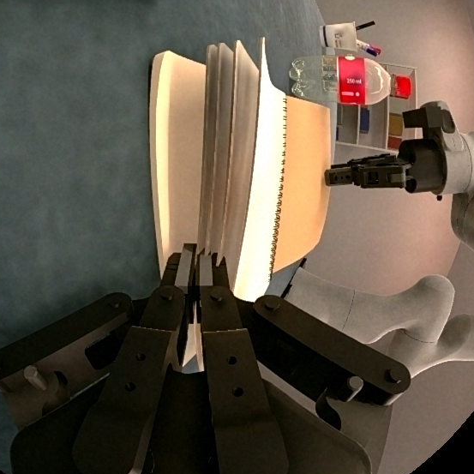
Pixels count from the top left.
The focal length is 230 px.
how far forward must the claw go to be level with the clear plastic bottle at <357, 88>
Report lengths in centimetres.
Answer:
About 11.9 cm.
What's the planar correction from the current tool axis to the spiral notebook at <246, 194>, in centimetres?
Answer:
Right by 2.9 cm, up by 2.8 cm.
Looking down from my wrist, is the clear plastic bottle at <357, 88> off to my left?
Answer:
No.
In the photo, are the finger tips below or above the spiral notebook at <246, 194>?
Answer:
Below.
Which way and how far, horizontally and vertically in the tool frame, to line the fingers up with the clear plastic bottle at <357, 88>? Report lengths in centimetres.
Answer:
Right by 16.2 cm, up by 12.0 cm.
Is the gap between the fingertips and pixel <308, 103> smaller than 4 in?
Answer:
No.
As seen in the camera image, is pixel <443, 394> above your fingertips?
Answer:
No.
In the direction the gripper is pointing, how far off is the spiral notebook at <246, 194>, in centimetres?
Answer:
About 3.3 cm.
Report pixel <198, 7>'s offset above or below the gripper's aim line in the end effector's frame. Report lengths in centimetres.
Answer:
Up by 14.2 cm.
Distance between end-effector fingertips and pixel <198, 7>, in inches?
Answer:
About 5.8 in.
